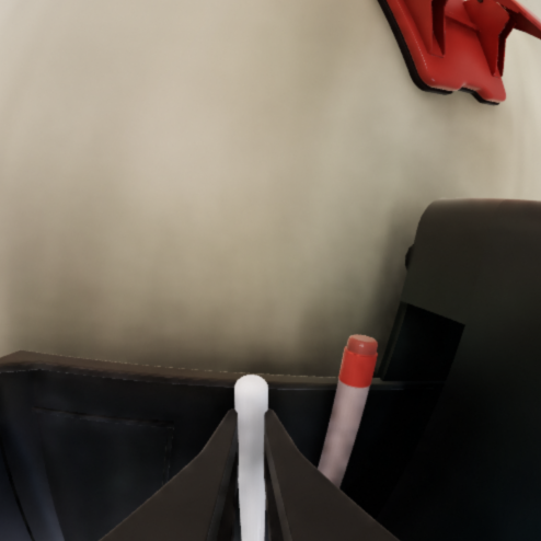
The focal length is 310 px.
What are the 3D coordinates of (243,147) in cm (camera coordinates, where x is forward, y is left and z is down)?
(12.2, 1.1, -5.2)

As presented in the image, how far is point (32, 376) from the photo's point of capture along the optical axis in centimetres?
7.6

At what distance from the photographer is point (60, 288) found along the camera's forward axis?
104 millimetres

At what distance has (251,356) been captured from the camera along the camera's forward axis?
135 mm

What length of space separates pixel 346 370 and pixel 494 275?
6.5cm

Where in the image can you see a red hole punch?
[471,49]

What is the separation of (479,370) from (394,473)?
0.369 ft

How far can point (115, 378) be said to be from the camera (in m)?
0.085

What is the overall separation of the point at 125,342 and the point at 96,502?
0.073 m

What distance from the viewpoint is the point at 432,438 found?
0.295 ft

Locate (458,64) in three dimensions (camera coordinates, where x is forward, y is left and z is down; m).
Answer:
(0.141, -0.117, -0.138)

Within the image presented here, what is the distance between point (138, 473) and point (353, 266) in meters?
0.134

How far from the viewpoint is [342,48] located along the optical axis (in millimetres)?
130

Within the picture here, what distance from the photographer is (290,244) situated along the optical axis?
0.135 meters

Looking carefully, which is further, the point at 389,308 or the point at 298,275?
the point at 389,308

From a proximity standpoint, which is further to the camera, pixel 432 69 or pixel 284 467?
pixel 432 69

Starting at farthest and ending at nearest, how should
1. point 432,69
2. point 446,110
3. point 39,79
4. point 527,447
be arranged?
1. point 446,110
2. point 432,69
3. point 39,79
4. point 527,447

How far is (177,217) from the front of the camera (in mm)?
117
